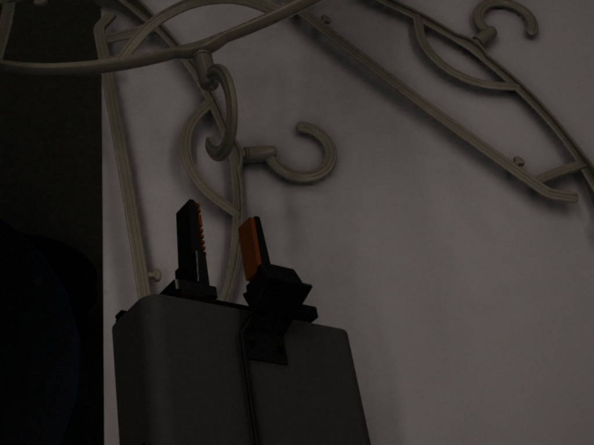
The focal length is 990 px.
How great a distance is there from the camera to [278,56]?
0.914m

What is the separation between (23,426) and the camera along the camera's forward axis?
108.9 cm

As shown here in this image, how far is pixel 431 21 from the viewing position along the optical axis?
0.941 m

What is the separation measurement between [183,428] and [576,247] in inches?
18.13

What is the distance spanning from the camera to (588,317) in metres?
0.790

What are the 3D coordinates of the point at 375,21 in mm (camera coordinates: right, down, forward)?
(75, -193, 952)

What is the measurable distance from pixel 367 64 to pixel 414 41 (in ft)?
0.237

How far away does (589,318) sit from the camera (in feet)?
2.589

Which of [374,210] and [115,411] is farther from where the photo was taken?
[374,210]

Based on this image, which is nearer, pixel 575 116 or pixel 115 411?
pixel 115 411

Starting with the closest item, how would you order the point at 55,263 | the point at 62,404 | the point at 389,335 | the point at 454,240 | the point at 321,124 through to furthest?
1. the point at 389,335
2. the point at 454,240
3. the point at 321,124
4. the point at 62,404
5. the point at 55,263

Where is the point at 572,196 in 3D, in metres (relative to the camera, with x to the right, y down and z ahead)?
(0.232, -0.022, 0.834)

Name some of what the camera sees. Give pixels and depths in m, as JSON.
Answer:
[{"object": "grey plastic hanger", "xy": [278, 13], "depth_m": 0.675}]

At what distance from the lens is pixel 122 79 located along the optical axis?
88.0 centimetres

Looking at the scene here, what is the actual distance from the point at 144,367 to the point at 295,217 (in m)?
0.340

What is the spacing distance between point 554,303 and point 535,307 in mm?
17

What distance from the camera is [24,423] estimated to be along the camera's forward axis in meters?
1.090

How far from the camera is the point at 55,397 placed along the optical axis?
1111 mm
